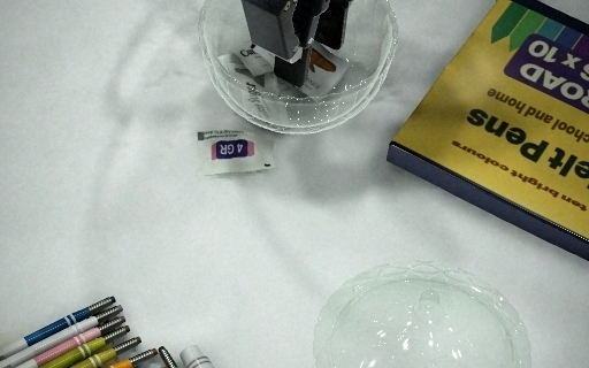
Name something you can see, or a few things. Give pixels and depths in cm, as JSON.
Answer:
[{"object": "sugar packet", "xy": [253, 158], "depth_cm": 115.0}, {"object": "sweetener packet", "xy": [251, 55], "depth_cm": 118.3}]

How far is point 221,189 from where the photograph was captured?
1141 millimetres

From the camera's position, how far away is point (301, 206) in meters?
1.135

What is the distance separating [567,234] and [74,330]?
0.295 meters

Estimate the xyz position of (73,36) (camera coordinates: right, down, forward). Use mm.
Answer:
(-143, -96, 1217)

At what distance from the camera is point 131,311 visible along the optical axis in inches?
42.52

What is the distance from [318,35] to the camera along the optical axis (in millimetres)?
1197

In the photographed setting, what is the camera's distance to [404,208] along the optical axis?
1.137 m

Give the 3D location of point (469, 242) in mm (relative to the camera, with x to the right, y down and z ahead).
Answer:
(105, 35, 1122)

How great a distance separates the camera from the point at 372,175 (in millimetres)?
1153

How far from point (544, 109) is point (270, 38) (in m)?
0.185

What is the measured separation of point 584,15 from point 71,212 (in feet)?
1.220

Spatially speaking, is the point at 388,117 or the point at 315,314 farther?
the point at 388,117

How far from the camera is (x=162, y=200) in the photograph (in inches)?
44.61

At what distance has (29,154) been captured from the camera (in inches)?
45.35

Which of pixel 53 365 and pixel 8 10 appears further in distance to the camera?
pixel 8 10

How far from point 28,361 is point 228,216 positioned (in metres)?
0.157

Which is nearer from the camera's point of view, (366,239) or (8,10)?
(366,239)
